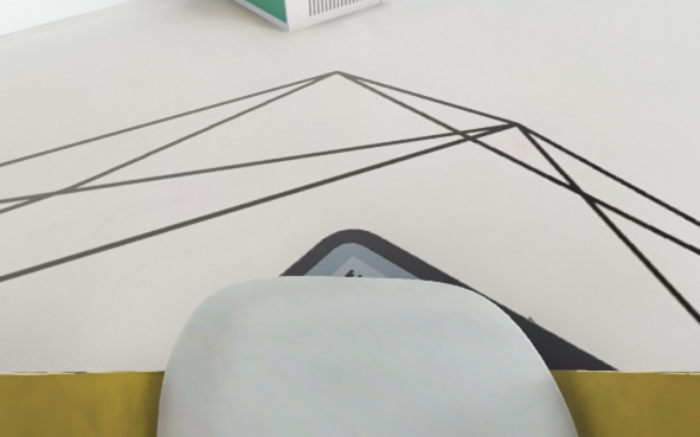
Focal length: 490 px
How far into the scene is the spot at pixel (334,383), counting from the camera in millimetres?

79 mm.

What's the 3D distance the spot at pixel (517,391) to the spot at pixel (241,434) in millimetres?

44 mm.

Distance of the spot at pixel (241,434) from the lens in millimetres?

72 mm.

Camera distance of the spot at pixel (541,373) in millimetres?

81 mm.

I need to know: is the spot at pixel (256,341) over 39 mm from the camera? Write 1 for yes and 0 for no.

1

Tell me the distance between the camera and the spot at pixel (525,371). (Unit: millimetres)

81 mm.

